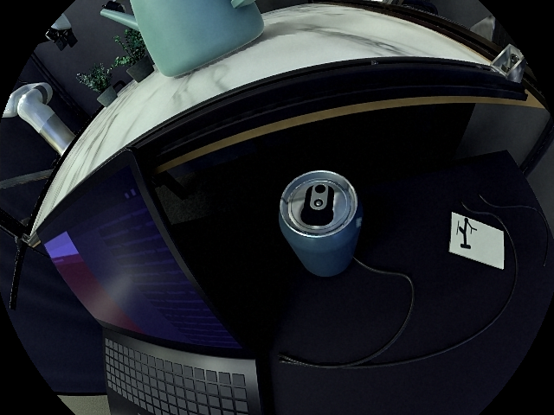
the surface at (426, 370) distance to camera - 0.125 m.
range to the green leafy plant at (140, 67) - 0.318 m.
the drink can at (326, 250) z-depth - 0.131 m.
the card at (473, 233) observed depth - 0.176 m.
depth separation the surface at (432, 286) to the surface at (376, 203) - 0.075 m.
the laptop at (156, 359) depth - 0.196 m.
